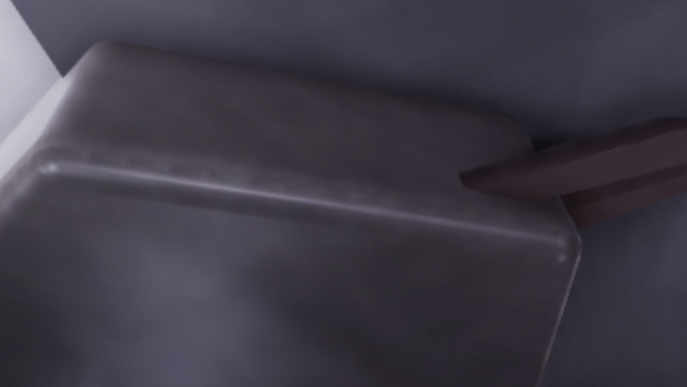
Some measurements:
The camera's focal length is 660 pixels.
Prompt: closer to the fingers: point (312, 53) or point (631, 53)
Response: point (312, 53)

